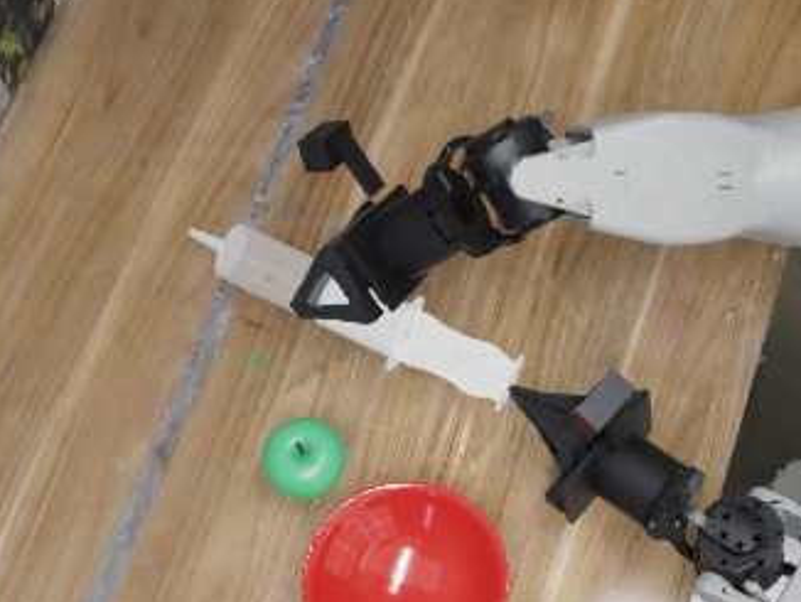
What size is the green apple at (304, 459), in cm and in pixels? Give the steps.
Actual span ≈ 6.7 cm
Endpoints: (304, 417), (304, 500)
Apparent span = 500 - 417 = 83 px
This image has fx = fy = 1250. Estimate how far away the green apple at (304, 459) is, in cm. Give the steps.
Depth = focal length * actual span / apparent span = 1250 * 6.7 / 83 = 100.9 cm
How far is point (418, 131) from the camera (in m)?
1.18
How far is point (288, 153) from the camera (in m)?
1.17
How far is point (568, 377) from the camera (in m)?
1.11
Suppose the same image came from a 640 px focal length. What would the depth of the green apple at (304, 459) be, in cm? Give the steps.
Depth = focal length * actual span / apparent span = 640 * 6.7 / 83 = 51.7 cm
